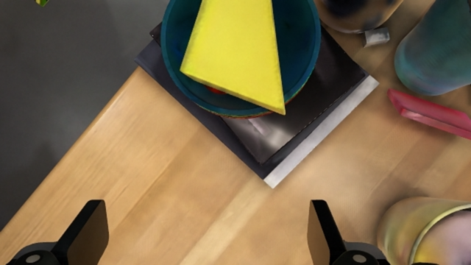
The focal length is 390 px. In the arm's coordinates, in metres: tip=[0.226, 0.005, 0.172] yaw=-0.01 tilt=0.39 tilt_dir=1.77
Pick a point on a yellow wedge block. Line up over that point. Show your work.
Yellow wedge block: pixel (243, 63)
Going straight down, the gripper lands at: (244, 176)
Error right in the picture ≈ 0.011 m
Error up in the picture ≈ 0.082 m
Picture right, in the arm's axes = (cos(yaw), sin(yaw)) = (cos(-0.01), sin(-0.01)) = (1.000, -0.010)
Picture up, in the arm's axes = (-sin(yaw), cos(yaw)) = (0.010, 1.000)
Move = error right · picture right + error up · picture up = 0.011 · (1.000, -0.010) + 0.082 · (0.010, 1.000) = (0.012, 0.082) m
Goal = tip + move = (0.226, 0.005) + (0.012, 0.082) = (0.238, 0.087) m
Distance to move = √(0.012² + 0.082²) = 0.083 m
Already lined up (within 0.02 m)? 0.083 ≥ 0.02, so no
